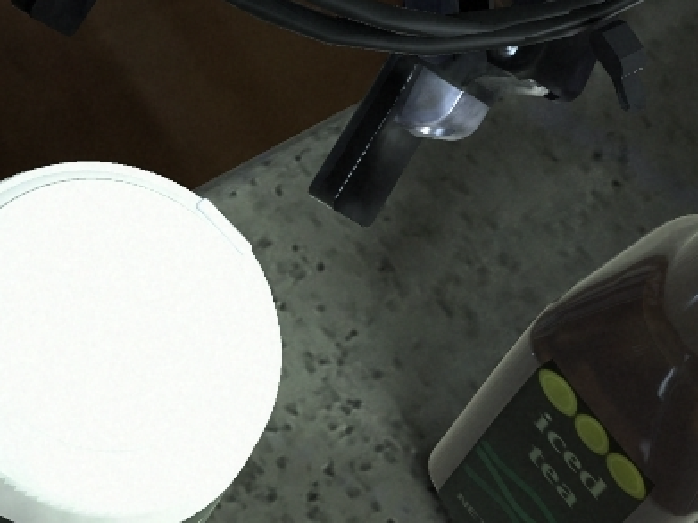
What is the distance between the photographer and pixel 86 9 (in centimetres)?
100.0

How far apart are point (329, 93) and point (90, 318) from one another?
4.036ft

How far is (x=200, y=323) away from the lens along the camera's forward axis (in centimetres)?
94.5

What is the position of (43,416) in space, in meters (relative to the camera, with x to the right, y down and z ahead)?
(-0.066, 0.034, 0.929)

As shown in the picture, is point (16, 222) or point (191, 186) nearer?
point (16, 222)

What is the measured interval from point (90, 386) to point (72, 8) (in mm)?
106

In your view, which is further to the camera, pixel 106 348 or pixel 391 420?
pixel 391 420

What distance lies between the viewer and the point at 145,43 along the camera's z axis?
215.1 cm

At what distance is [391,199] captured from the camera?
1.20 m

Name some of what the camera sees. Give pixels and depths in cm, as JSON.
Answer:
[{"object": "brown bottle", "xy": [684, 366], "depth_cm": 103.2}]

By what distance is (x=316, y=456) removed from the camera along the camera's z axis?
116.7cm

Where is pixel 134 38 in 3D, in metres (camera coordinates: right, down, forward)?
(-0.107, -0.112, 2.151)

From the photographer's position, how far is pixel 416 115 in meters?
0.94

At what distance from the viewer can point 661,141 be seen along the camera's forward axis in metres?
1.22

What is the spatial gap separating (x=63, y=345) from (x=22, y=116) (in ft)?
3.92

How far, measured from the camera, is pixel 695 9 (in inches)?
48.89

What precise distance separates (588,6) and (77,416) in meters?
0.18

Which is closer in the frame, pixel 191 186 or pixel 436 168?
pixel 436 168
